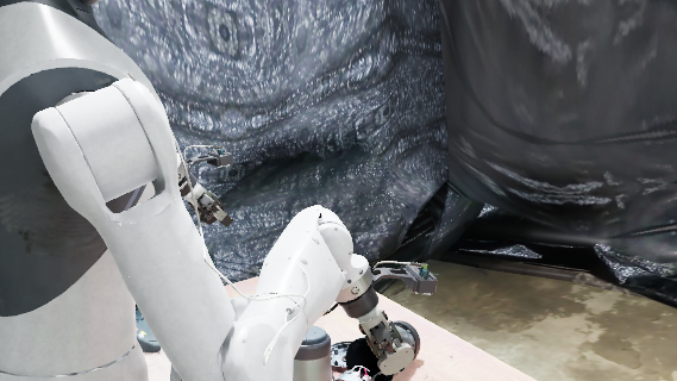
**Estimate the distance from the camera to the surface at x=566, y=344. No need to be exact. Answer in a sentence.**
It's about 2.8 m away.

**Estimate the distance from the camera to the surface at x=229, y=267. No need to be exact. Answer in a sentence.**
It's about 2.7 m away.

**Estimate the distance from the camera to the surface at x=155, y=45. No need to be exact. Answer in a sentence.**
It's about 2.4 m away.

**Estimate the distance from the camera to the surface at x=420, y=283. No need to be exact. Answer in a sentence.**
It's about 1.1 m away.

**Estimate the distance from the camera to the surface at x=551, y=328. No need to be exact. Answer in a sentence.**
It's about 2.9 m away.

